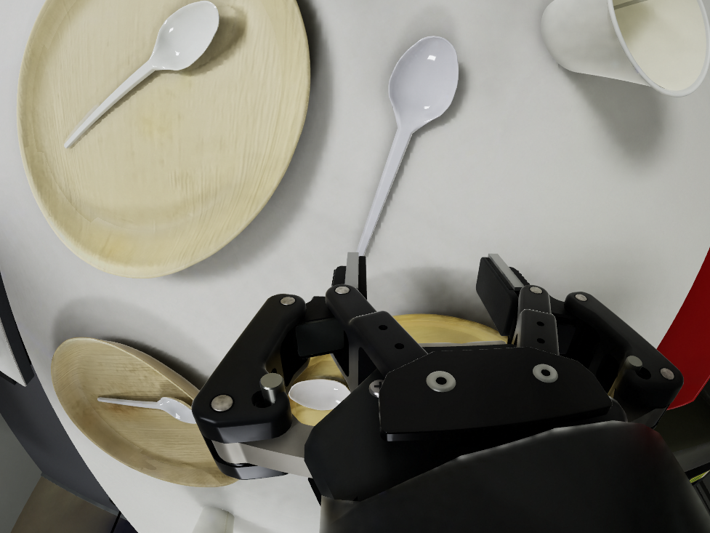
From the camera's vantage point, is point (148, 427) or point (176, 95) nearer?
point (176, 95)

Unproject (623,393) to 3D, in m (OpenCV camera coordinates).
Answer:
(0.077, 0.037, 0.075)

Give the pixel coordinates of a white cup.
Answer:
(585,24)

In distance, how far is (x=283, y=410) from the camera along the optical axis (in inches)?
2.89

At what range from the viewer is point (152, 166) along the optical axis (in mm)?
206

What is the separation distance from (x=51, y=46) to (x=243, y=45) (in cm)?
17.2

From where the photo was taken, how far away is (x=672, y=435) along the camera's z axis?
61.2cm

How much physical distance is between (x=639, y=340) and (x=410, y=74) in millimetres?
175

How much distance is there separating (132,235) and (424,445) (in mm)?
248

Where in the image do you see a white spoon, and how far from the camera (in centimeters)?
[431,94], 18.5 centimeters

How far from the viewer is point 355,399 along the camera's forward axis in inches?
3.09

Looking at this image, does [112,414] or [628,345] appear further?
[112,414]

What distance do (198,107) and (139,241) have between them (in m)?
0.107

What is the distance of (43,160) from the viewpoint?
195 millimetres

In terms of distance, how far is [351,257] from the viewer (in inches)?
6.01

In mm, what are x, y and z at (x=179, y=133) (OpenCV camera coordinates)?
(-114, -86, 196)

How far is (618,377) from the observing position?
81 millimetres

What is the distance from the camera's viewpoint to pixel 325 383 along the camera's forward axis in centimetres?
28.1
